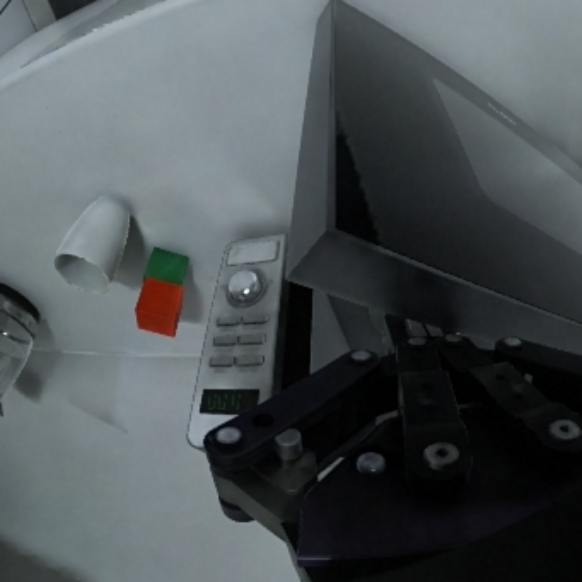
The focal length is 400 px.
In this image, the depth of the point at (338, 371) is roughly 4 inches.
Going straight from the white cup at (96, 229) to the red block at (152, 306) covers 4 inches.
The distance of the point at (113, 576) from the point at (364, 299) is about 29 inches.
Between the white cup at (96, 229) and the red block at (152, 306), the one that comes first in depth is the white cup.
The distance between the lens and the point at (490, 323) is 5 inches.
